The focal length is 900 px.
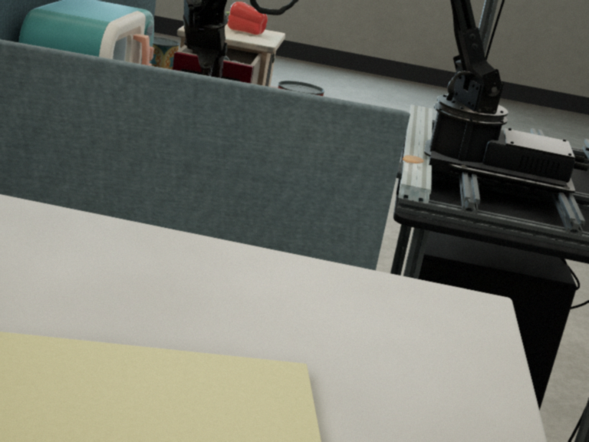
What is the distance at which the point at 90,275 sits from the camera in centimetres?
62.5

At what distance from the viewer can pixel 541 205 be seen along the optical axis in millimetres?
1286

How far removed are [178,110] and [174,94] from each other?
18 millimetres

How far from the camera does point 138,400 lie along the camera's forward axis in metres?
0.478

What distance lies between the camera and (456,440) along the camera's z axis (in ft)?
1.664

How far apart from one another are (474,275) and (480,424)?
0.952 m

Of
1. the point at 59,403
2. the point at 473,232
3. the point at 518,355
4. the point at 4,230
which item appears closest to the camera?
the point at 59,403

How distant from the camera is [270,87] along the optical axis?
0.899 meters

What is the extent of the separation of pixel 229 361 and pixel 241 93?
425mm

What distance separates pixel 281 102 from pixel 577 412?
1.410 m

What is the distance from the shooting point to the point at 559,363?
7.361 ft

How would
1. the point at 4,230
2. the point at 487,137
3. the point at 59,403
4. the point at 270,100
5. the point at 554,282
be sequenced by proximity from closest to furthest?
the point at 59,403, the point at 4,230, the point at 270,100, the point at 487,137, the point at 554,282

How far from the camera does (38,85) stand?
3.007 ft

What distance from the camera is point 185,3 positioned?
113.2 centimetres

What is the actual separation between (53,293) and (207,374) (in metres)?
0.139

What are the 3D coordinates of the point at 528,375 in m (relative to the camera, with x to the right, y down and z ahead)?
(0.154, 0.102, 0.595)

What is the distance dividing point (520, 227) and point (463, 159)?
0.155 meters

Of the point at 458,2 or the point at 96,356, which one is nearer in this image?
the point at 96,356

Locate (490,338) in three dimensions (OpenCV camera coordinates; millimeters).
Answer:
(138, 83, 637)

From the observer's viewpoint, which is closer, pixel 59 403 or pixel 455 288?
pixel 59 403

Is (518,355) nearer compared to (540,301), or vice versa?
(518,355)

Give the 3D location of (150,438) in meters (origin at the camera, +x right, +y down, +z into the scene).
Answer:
(-0.071, 0.108, 0.449)

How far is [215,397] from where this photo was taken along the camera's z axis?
0.493 m
